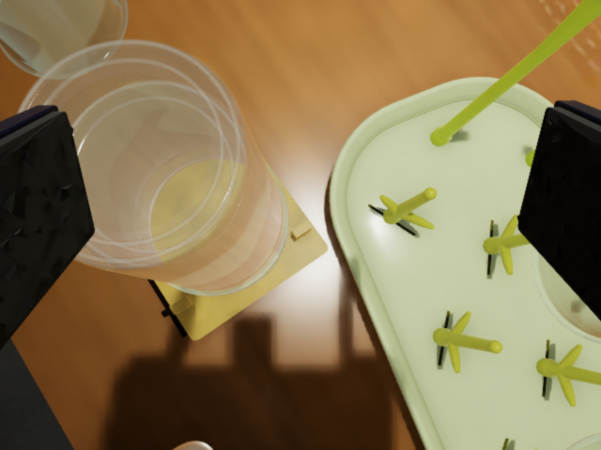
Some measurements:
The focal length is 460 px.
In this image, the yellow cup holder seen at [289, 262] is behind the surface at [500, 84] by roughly 0.083 metres.
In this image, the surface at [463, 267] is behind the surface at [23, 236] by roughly 0.221 metres.
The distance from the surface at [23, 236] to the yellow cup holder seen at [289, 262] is 0.243 metres.
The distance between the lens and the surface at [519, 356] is 0.285 metres.
